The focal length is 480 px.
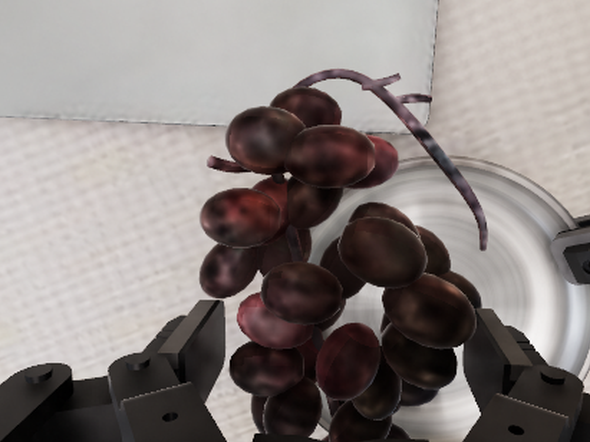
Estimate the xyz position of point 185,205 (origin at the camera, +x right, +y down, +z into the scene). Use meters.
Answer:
(-0.066, -0.010, 0.305)

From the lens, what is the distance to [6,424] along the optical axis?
3.55 inches

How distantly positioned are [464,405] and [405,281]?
5.49 inches

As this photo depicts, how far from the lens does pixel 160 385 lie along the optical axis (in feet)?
0.33

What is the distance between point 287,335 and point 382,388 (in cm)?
3.1

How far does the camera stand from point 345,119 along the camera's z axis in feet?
0.90

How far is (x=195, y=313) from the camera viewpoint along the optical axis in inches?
5.48

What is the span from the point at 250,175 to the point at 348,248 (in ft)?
0.62

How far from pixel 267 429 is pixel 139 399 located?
0.228 ft

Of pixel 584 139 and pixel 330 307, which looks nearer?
pixel 330 307

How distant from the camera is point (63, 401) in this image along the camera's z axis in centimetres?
10.4

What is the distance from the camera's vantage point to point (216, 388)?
330 millimetres

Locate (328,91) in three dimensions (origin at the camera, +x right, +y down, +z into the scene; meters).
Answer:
(0.020, -0.073, 0.269)

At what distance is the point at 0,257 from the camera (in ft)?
1.07

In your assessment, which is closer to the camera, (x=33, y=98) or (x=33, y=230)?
(x=33, y=98)

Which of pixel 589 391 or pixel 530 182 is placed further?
pixel 589 391

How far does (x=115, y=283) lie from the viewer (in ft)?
1.06
